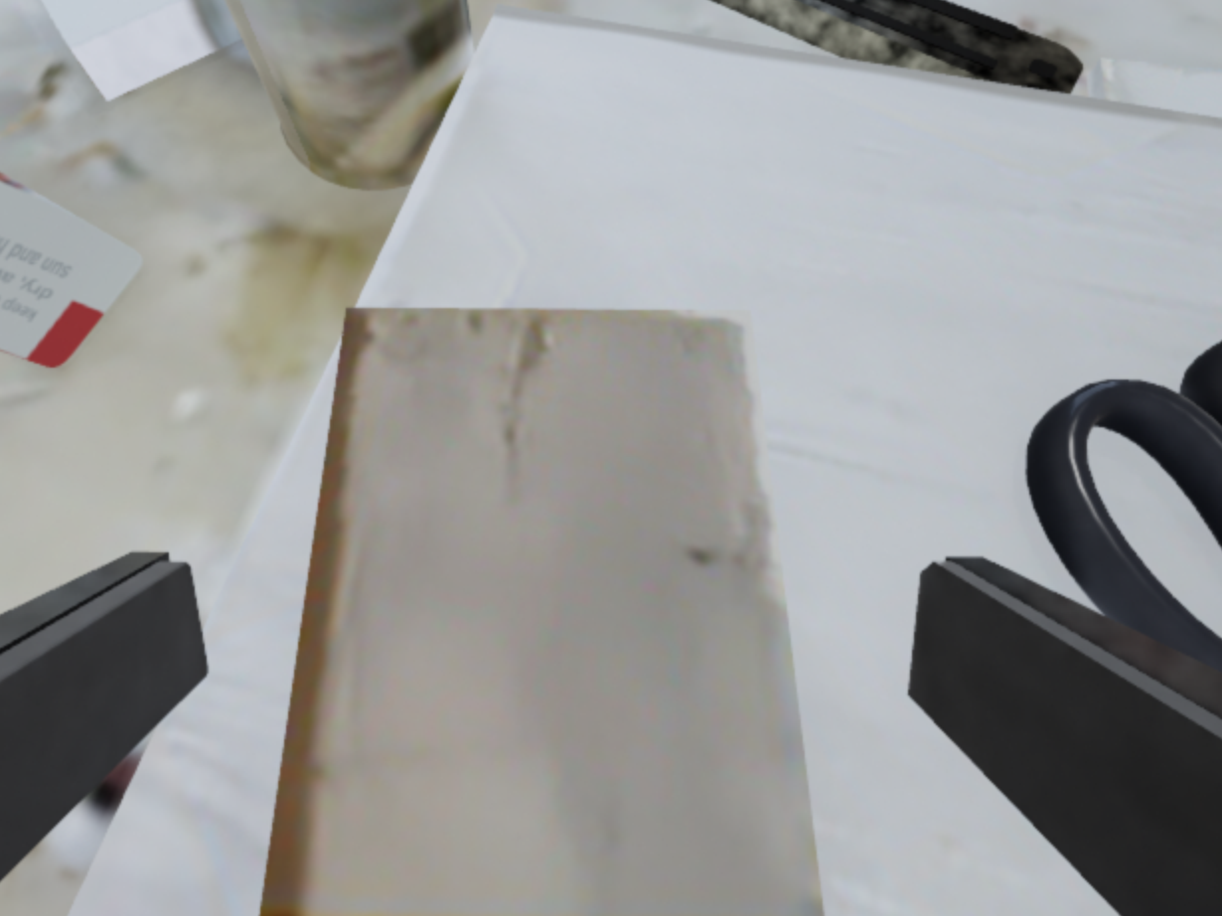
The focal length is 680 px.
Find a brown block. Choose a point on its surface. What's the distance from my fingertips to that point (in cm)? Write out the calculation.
Where the fingertips would meet: pixel (552, 622), depth ≈ 7.6 cm
Brown block: pixel (481, 736), depth ≈ 8.9 cm
Ahead = object depth - fingertip depth = 8.9 - 7.6 = 1.3 cm
Right of the fingertips ≈ -0.9 cm
Down from the fingertips ≈ 1.6 cm
Total distance = √(ahead² + right² + down²) = √(1.3² + (-0.9)² + 1.6²) = 2.2 cm
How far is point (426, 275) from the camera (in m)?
0.152
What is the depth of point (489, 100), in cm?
17.2
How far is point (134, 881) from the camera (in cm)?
10.8
